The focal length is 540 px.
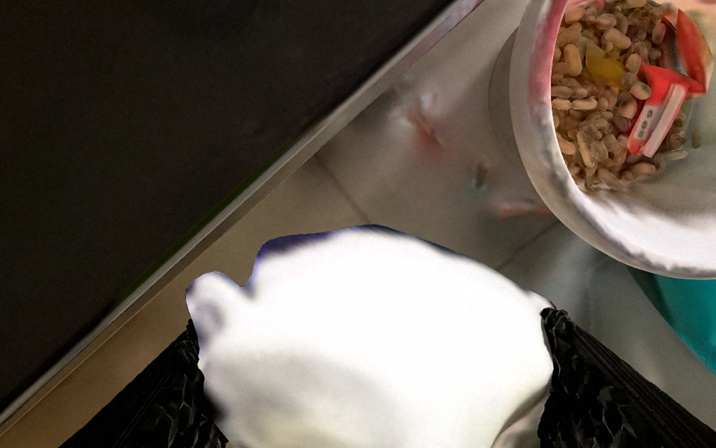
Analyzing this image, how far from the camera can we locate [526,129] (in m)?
0.346

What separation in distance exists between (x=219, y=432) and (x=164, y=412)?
0.025 metres

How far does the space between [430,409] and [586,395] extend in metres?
0.024

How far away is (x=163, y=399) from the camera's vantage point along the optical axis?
6.9 cm

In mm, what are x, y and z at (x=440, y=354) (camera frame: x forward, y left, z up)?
(79, -12, -19)

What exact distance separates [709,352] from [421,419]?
470 mm

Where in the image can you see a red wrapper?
[657, 105]

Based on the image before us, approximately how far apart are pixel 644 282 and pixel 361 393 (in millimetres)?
545

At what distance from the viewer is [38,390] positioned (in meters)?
0.384

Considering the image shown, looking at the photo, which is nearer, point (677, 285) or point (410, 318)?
point (410, 318)

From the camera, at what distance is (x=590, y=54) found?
0.464m

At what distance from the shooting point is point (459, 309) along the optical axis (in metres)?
0.087

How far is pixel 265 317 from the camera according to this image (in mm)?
80

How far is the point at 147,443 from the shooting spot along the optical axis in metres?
0.062

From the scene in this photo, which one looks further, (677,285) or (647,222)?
(677,285)

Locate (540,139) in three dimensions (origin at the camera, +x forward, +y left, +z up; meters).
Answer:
(0.330, -0.111, 0.051)

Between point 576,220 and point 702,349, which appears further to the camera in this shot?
point 702,349

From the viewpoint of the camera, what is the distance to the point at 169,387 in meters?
0.071
